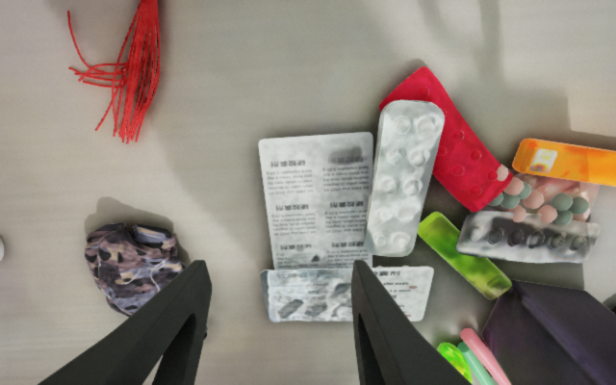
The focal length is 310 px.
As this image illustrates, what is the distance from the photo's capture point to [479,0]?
0.145 m

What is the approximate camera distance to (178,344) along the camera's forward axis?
8.4 centimetres

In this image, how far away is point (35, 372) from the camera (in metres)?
0.237

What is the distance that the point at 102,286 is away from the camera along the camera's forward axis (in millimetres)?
183

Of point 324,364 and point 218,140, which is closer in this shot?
point 218,140

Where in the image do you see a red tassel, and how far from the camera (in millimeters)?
(133, 60), 154 millimeters

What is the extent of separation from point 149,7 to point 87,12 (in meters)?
0.033

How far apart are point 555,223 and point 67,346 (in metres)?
0.338

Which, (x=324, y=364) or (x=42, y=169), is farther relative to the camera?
(x=324, y=364)

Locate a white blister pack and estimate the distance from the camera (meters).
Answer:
(396, 225), 0.171 meters

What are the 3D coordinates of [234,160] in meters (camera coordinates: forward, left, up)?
(0.174, 0.042, 0.018)

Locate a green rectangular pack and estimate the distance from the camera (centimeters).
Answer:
[428, 229], 17.6 centimeters

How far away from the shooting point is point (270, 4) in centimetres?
14.7

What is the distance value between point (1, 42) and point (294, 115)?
15.1cm

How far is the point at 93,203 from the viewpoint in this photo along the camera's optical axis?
0.608 ft

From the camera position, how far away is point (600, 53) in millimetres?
152

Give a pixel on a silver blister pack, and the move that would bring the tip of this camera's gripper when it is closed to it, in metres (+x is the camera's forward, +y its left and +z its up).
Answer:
[577, 241], offset (0.081, -0.166, -0.003)

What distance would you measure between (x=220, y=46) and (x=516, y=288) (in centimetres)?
22.0

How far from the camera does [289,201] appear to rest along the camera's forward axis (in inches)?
6.86

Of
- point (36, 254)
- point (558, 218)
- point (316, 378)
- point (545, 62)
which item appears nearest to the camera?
point (545, 62)

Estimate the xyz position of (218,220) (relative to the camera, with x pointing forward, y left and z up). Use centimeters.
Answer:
(18.8, 5.5, -1.7)
